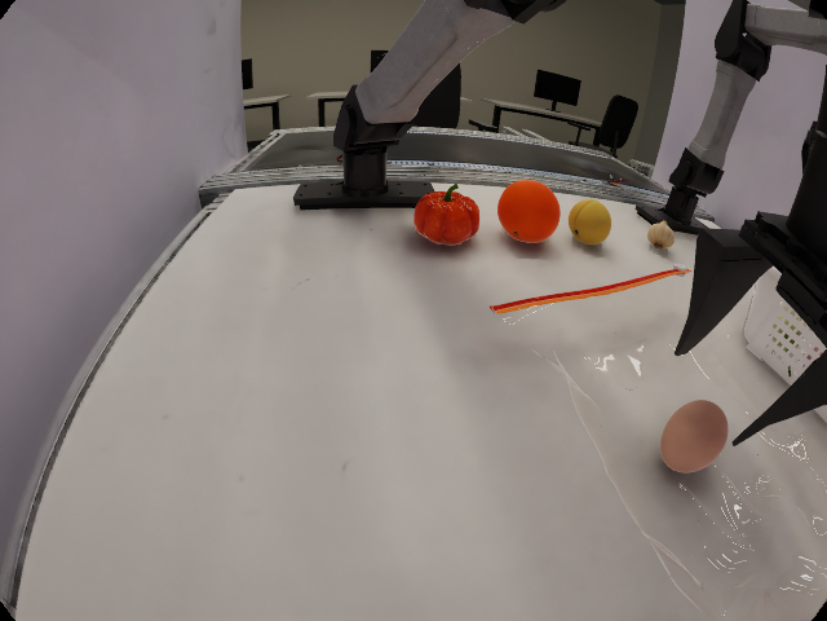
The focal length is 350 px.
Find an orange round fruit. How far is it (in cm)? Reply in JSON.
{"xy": [516, 212], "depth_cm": 36.7}
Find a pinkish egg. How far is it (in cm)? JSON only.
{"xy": [695, 431], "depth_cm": 15.2}
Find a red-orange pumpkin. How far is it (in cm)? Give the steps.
Pixel: (459, 223)
Edges: (416, 229), (478, 206)
Span in pixels = sqrt((478 - 416)**2 + (229 - 206)**2) = 66 px
Real span ~ 7.3 cm
Depth = focal length * real span / span in pixels = 350 * 7.3 / 66 = 38.7 cm
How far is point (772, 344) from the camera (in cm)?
23.7
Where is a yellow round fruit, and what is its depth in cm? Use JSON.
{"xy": [589, 221], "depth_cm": 38.7}
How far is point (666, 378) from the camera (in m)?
0.241
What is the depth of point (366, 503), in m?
0.163
